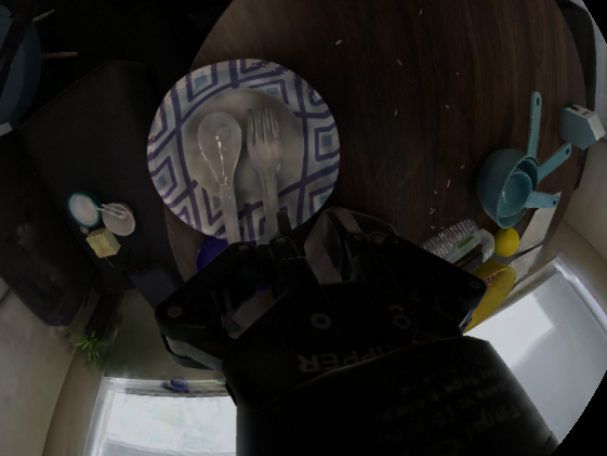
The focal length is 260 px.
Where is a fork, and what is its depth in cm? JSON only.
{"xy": [269, 160], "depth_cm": 19.5}
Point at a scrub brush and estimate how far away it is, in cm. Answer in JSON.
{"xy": [456, 247], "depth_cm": 26.4}
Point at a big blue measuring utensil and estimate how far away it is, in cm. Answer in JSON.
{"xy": [498, 161], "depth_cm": 19.7}
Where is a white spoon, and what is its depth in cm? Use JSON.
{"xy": [211, 139], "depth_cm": 20.8}
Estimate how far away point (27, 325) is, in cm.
89.9
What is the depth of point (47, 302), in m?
0.790
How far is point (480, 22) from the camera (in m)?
0.151
